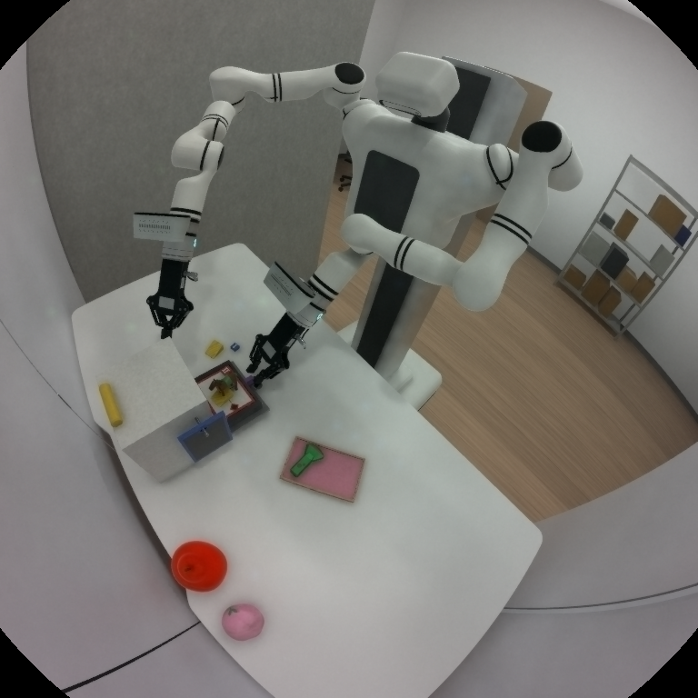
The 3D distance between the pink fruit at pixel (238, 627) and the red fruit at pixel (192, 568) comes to 0.11 metres.
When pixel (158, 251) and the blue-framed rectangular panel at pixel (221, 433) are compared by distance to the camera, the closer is the blue-framed rectangular panel at pixel (221, 433).
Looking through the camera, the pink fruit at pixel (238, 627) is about 0.29 metres away.
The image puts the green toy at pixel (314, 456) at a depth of 0.54 metres.
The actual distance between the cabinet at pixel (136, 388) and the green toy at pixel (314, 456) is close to 0.33 metres.
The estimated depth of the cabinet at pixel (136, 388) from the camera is 0.38 metres.
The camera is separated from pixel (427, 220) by 0.51 metres.
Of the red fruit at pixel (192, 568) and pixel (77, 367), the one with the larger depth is pixel (77, 367).
